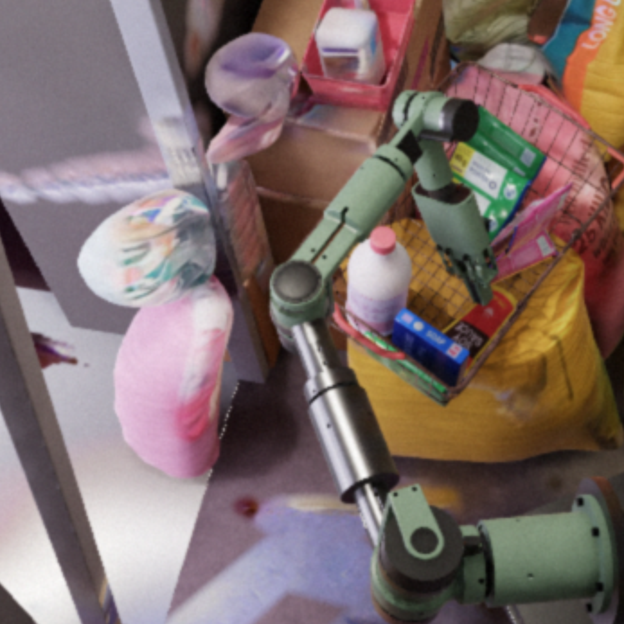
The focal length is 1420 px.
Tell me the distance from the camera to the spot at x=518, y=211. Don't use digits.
two hundred thirty-one centimetres
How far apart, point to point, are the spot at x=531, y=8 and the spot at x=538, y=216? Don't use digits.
forty-four centimetres
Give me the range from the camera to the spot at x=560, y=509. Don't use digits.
two hundred five centimetres
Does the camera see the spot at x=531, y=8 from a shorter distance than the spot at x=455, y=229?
no
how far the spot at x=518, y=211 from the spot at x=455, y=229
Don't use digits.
thirty-nine centimetres
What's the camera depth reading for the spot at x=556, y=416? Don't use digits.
two hundred twenty-four centimetres
